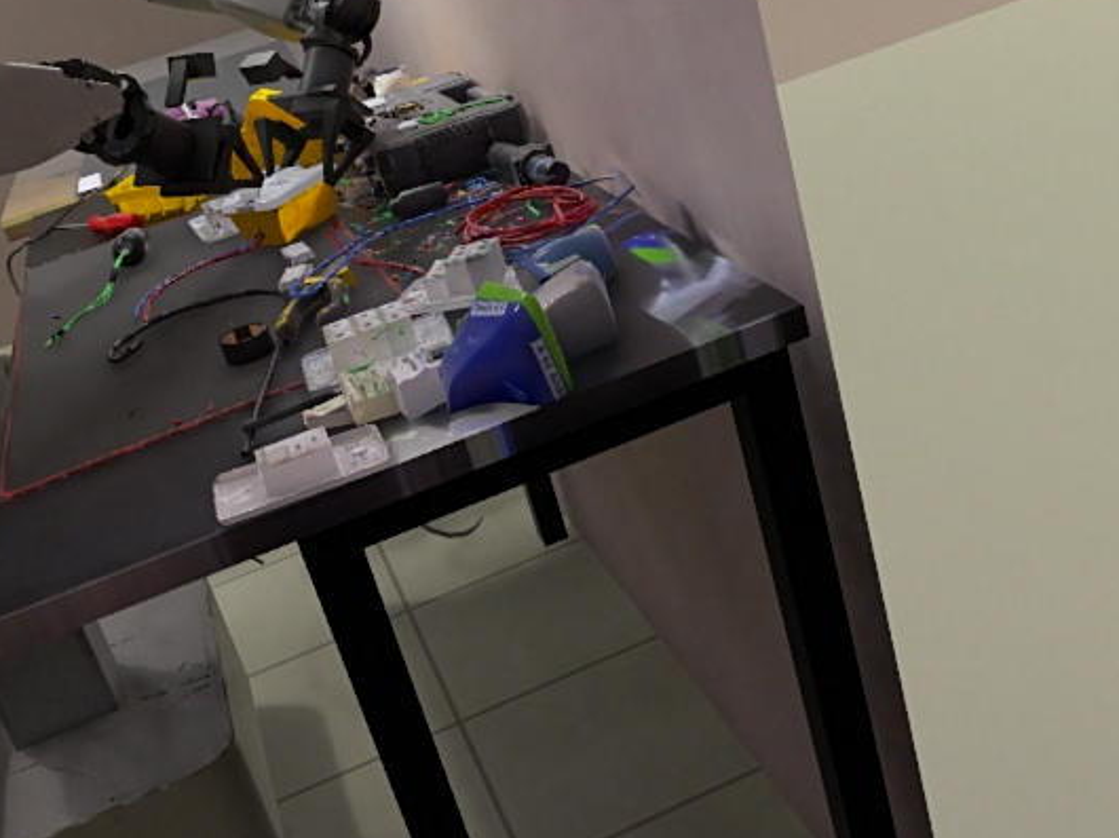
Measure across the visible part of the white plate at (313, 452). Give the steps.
Physical size: about 11.8 cm
Edge pixels: (213, 497), (382, 437)
Size in the image = sqrt((382 - 213)^2 + (497 - 437)^2) = 179 px
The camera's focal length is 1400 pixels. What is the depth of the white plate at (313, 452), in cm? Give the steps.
Depth = focal length * physical size / size in the image = 1400 * 11.8 / 179 = 92.3 cm
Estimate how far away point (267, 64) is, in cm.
146.0
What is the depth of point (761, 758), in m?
1.612
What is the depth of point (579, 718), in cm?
180.0
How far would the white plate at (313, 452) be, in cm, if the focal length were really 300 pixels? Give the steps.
Depth = focal length * physical size / size in the image = 300 * 11.8 / 179 = 19.8 cm
